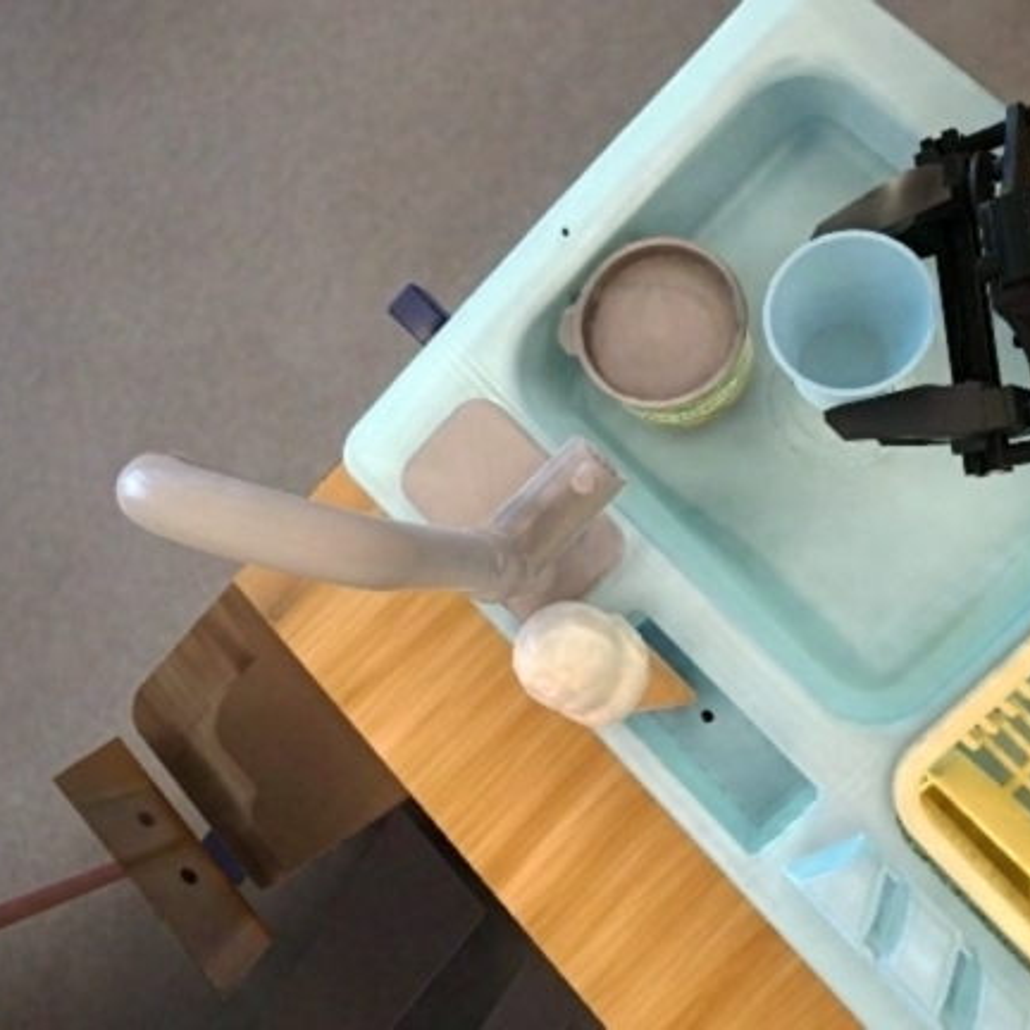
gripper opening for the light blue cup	4.8 cm
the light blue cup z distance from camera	33.8 cm
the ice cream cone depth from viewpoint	32.0 cm
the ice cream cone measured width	4.9 cm
